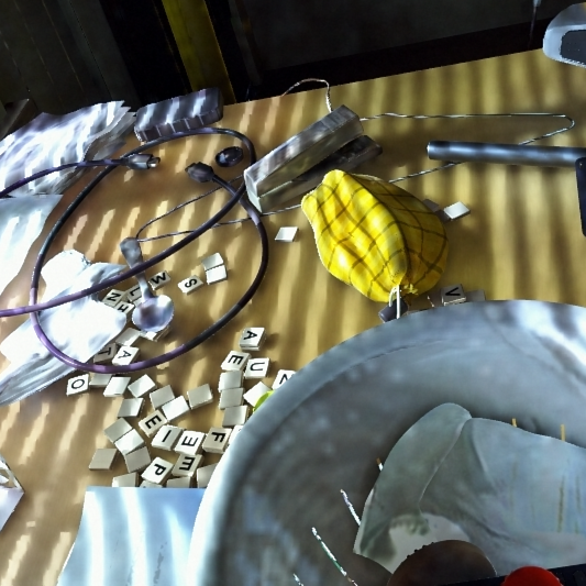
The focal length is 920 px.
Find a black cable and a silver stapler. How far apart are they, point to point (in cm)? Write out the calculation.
Black cable: pixel (145, 161), depth ≈ 102.2 cm
Silver stapler: pixel (285, 175), depth ≈ 90.4 cm
Gap in the image plane ≈ 16.3 cm
Depth gap = 102.2 - 90.4 = 11.8 cm
Straight-line distance = √(gap in the image plane² + depth gap²) = √(16.3² + 11.8²) = 20.1 cm
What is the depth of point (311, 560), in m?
0.498
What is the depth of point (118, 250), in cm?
92.2
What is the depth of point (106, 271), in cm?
86.2
